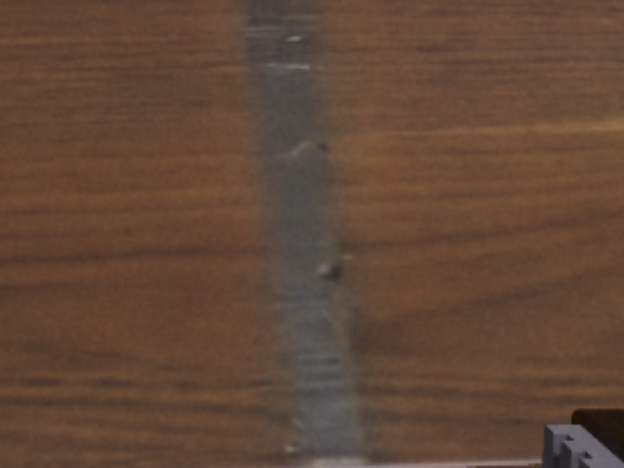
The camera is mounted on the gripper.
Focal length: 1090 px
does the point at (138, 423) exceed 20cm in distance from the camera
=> yes
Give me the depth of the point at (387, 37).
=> 35.5cm
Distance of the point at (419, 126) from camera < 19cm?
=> no
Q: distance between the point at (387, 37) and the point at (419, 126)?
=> 4.1cm
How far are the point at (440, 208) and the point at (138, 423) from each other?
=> 10.7cm
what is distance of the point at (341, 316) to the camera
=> 28.0cm
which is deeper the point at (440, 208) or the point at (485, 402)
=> the point at (440, 208)
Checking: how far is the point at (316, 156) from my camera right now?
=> 31.7cm
